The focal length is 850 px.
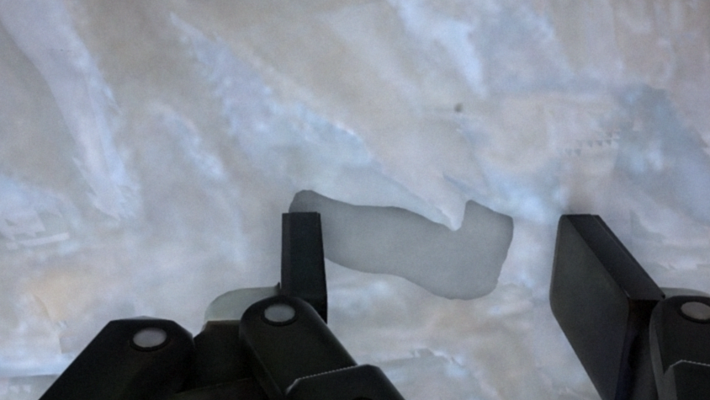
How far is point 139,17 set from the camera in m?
0.144

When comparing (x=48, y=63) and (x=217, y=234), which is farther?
(x=217, y=234)

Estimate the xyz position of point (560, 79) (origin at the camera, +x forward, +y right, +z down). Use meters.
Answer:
(0.158, 0.038, -0.022)

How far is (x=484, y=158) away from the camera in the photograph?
0.559ft

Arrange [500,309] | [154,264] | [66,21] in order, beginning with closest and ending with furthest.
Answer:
[66,21] → [154,264] → [500,309]

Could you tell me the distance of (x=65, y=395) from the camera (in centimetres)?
10.4

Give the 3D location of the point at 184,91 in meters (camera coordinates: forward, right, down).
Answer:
(0.152, -0.031, -0.019)

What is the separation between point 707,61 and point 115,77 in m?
0.104

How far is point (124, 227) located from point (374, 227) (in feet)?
0.167

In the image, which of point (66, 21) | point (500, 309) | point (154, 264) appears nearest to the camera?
point (66, 21)

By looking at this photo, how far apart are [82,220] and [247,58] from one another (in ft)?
0.146

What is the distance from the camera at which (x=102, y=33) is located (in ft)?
0.462

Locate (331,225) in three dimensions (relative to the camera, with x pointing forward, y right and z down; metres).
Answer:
(0.178, -0.005, 0.005)

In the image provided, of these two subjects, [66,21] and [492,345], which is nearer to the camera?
[66,21]

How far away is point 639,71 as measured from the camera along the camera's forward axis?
153 millimetres

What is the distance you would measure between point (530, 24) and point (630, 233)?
0.051 metres

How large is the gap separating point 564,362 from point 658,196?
0.045m

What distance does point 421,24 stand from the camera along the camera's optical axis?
0.158 meters

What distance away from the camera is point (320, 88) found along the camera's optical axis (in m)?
0.155

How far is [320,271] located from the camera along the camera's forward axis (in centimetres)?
14.2

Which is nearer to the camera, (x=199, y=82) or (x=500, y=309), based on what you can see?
(x=199, y=82)

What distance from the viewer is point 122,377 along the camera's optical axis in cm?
10.9

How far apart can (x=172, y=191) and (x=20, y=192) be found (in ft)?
0.090
